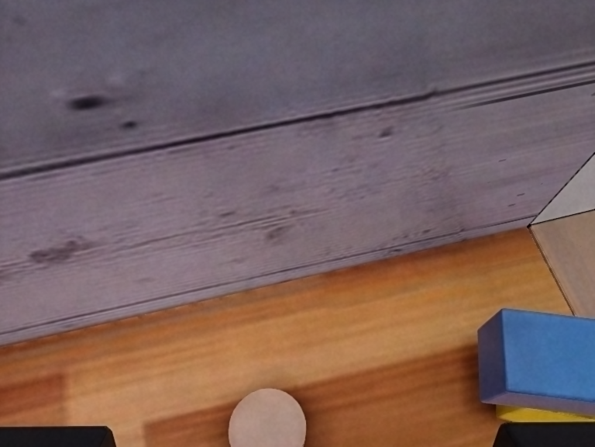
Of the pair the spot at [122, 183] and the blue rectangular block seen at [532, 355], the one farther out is the blue rectangular block seen at [532, 355].
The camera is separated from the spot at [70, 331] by 23 centimetres.
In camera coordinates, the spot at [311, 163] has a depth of 15 centimetres.
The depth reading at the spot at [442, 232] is 23 centimetres.
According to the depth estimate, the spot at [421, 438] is 21 centimetres from the camera.
